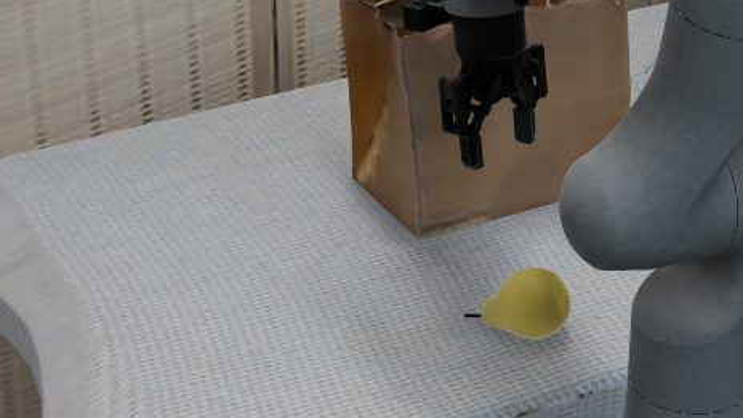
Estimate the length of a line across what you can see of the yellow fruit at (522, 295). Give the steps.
Actual size: about 7.1 cm
Edge pixels: (510, 332), (533, 267)
Size in the image = sqrt((533 - 510)^2 + (332 - 267)^2) = 69 px
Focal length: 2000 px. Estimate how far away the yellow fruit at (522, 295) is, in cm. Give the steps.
Depth = focal length * actual size / size in the image = 2000 * 7.1 / 69 = 205.8 cm
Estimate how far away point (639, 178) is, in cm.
161.6
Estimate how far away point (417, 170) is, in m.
2.24
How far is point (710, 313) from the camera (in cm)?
170.3
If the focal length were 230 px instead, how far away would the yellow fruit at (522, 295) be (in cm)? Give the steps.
Depth = focal length * actual size / size in the image = 230 * 7.1 / 69 = 23.7 cm
